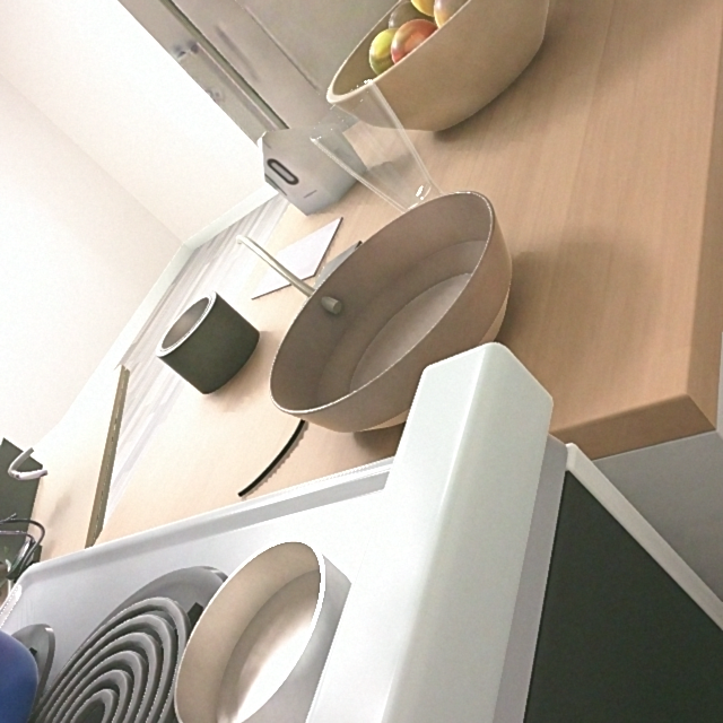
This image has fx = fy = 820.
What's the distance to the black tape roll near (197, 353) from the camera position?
~0.84 m
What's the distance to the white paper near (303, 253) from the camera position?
~0.97 m
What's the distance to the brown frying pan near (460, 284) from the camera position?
~0.63 m
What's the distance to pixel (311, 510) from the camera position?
~0.51 m
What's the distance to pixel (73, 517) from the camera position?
~1.33 m
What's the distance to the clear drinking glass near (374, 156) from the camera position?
~0.66 m
